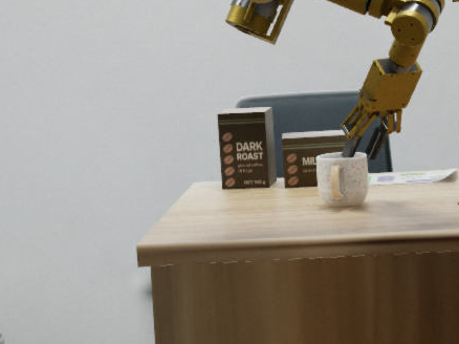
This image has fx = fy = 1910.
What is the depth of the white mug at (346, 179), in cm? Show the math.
Physical size ≈ 9.1 cm
Opposite edges: (317, 179), (367, 179)
Size in the image = 367 - 317 = 50 px
Depth = focal length × physical size / size in the image = 1910 × 9.1 / 50 = 347.6 cm
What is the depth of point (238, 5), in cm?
322.1
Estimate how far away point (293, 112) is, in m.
4.838
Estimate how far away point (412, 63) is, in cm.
332.6
